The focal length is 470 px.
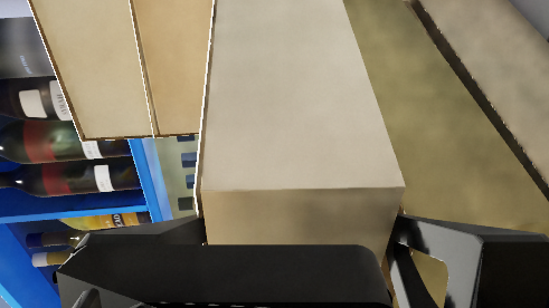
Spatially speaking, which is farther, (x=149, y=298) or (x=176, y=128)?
(x=176, y=128)

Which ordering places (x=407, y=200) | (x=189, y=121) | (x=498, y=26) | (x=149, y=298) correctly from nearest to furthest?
(x=149, y=298), (x=407, y=200), (x=498, y=26), (x=189, y=121)

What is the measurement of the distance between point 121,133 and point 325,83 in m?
0.290

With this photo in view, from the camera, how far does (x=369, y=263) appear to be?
0.323 ft

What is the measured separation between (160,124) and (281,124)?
0.278m

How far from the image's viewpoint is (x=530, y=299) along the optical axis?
112mm

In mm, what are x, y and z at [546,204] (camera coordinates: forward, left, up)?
(214, -124, -23)

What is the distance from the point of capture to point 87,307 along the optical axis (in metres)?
0.087

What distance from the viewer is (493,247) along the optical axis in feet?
0.352

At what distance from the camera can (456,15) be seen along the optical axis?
0.338 metres

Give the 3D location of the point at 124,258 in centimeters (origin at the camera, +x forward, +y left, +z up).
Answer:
(10.2, 3.3, -2.3)

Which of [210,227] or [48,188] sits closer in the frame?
[210,227]

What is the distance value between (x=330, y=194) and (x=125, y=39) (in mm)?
266

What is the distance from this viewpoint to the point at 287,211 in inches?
6.23

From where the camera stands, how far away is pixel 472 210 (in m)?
0.211

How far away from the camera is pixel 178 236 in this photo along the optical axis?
0.128m
